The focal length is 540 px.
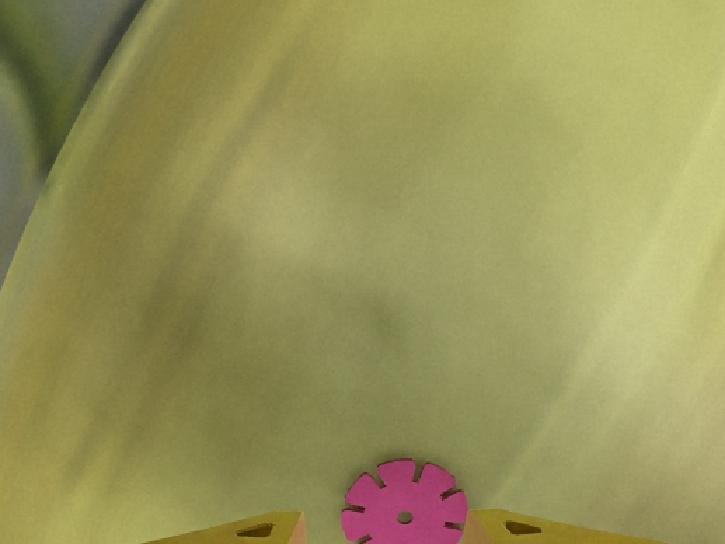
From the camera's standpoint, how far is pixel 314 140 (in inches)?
4.93

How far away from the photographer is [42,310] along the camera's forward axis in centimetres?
12.9

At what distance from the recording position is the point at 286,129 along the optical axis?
125 millimetres

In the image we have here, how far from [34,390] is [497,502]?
0.132m

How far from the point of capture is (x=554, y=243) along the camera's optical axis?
0.125m

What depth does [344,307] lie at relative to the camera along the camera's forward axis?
0.127 meters

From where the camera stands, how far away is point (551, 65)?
123 mm

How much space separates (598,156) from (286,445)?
10.7cm

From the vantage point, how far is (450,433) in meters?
0.128

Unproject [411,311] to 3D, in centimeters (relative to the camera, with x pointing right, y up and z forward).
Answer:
(1.2, -0.9, 12.7)

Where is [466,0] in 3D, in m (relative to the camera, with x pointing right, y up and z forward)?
(0.026, 0.069, 0.123)

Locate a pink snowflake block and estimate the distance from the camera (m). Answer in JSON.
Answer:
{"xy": [380, 513], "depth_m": 0.128}

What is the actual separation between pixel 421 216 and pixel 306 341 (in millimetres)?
41

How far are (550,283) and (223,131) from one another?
3.47 inches

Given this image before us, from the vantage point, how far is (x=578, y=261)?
0.125 meters
